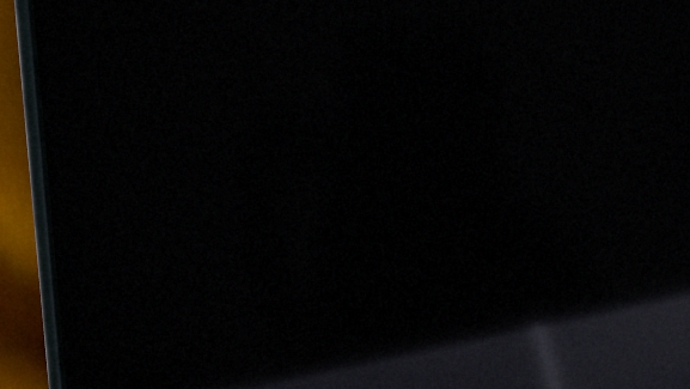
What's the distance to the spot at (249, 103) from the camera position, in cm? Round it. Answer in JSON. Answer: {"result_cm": 9}
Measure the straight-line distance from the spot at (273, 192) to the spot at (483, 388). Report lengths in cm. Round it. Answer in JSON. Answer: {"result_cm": 3}
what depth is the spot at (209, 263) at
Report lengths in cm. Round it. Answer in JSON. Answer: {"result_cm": 9}
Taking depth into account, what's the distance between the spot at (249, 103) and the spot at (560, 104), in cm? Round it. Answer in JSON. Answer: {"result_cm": 3}
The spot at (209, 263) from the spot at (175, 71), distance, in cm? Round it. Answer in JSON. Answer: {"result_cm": 2}
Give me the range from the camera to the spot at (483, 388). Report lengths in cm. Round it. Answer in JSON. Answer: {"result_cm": 9}
